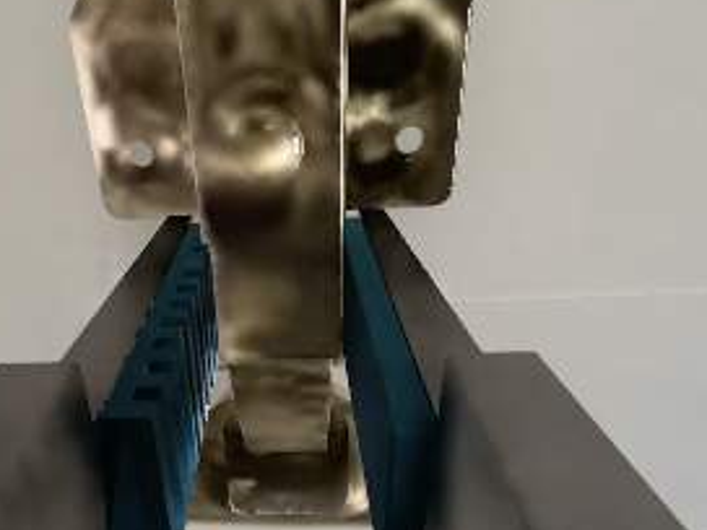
Input: Tell me the distance from the viewpoint to point x=222, y=255. Report lengths in centimetres. Answer in a sentence.
Output: I'd say 7.4 cm.
Input: Point x=671, y=435 — depth? Report lengths in centimetres. Tell me briefly.
Output: 17.4 cm, roughly.
Input: How far does point x=528, y=45 lie from the point of view of this shot? Report lengths in centimetres. Tell me briefly.
Output: Close to 13.4 cm.
Input: point x=183, y=3 or point x=684, y=113 nearer to camera
Tell me briefly.
Output: point x=183, y=3
Input: How far off is point x=94, y=53 from whoever took this picture? Report lengths in centimetres. Tell me briefly.
Output: Somewhere near 7.9 cm.
Input: What depth does the camera see point x=482, y=6 at? Report lengths in centimetres. Tell me briefly.
Output: Somewhere near 13.1 cm.
Input: Calculate the distance from point x=671, y=435 to point x=222, y=255. Report lengths in centimetres. Tell me briefly.
Output: Estimated: 15.3 cm.
